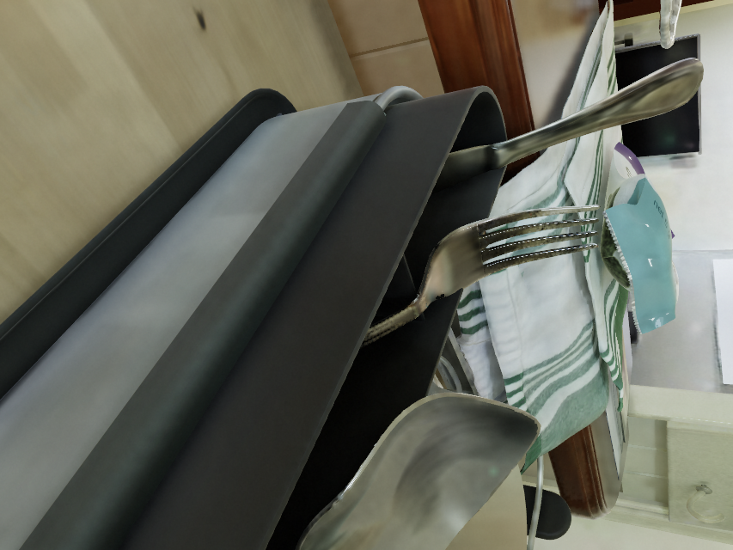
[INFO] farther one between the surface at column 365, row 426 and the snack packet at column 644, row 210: the snack packet at column 644, row 210
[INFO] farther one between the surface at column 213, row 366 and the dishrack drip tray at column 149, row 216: the dishrack drip tray at column 149, row 216
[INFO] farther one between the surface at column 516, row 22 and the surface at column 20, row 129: the surface at column 516, row 22
